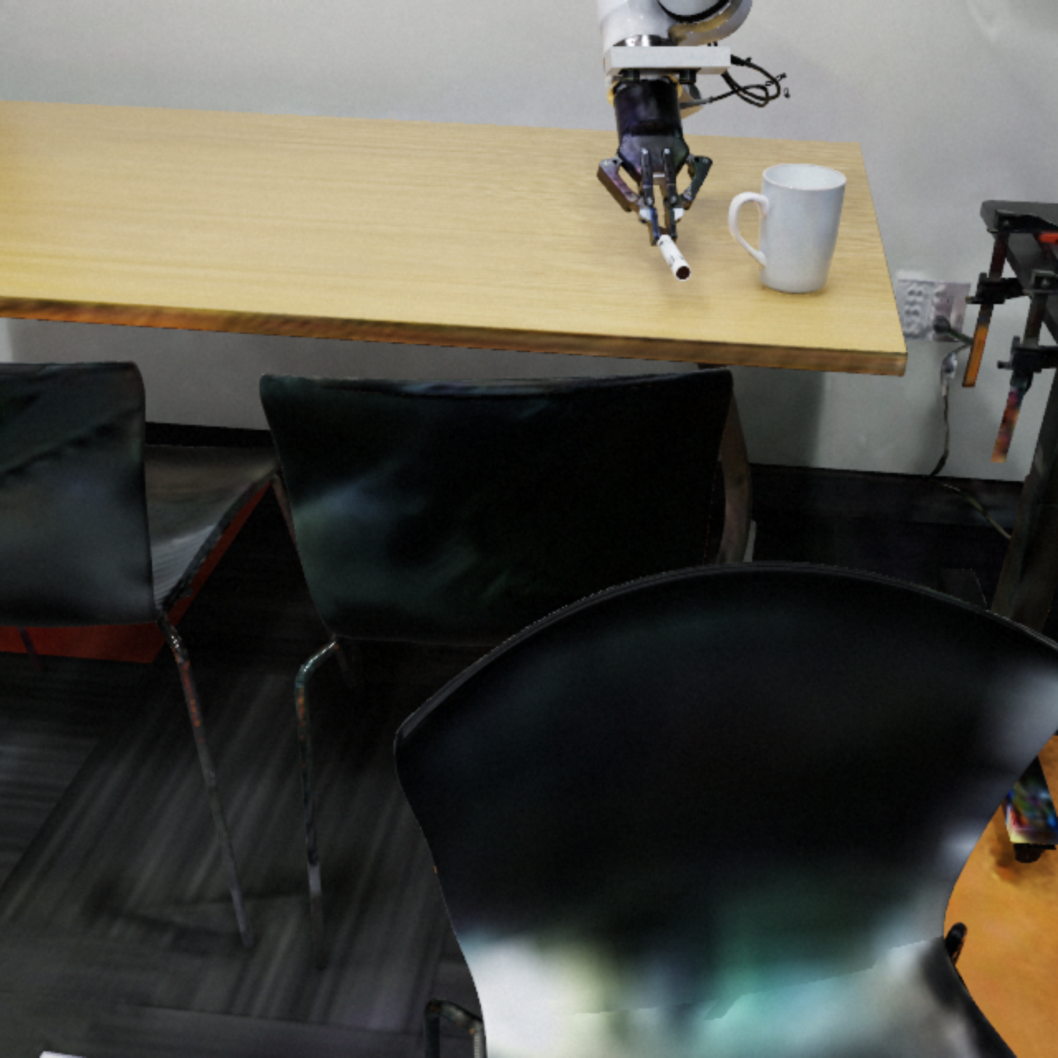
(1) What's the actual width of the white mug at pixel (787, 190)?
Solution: 4.8 inches
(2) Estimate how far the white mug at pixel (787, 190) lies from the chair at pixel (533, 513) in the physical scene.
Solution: 17.3 inches
